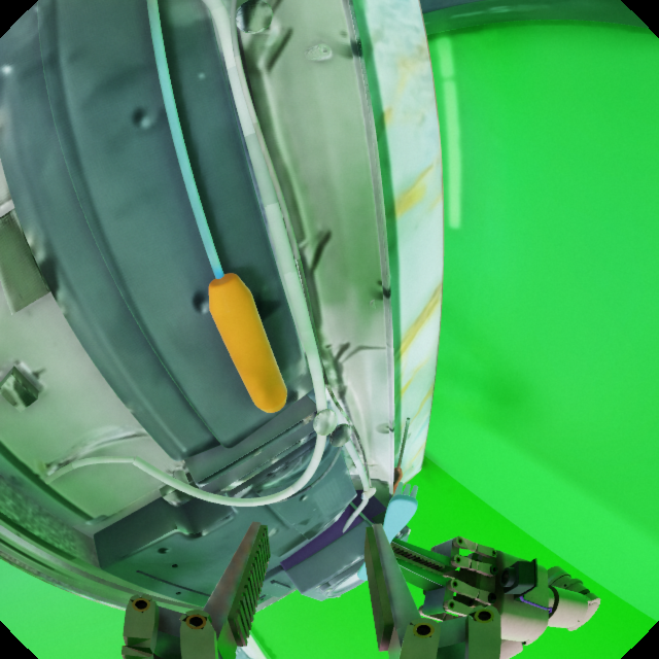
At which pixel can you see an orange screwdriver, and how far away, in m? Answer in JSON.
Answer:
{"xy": [252, 355], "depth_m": 0.155}

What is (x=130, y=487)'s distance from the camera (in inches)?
7.33

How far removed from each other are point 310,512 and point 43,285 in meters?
0.303

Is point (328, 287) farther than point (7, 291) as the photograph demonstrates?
Yes

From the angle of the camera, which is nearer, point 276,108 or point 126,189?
point 126,189

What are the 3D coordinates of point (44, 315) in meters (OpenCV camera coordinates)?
(-0.157, -0.008, 0.115)

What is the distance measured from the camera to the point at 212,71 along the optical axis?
0.319ft

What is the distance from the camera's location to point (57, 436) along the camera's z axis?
0.449 ft

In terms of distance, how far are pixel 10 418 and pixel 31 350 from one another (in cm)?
5.7

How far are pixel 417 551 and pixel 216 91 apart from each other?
0.308 metres

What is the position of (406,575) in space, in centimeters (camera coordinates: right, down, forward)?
(5.6, 17.9, 16.5)

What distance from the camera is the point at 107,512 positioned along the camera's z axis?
0.584 feet

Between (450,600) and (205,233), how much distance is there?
0.279 meters

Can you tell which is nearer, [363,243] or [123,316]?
[123,316]

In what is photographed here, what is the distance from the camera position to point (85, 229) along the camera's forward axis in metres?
0.102

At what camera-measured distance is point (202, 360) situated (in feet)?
0.527

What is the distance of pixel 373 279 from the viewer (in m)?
0.206

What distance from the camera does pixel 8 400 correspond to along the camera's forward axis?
102 millimetres
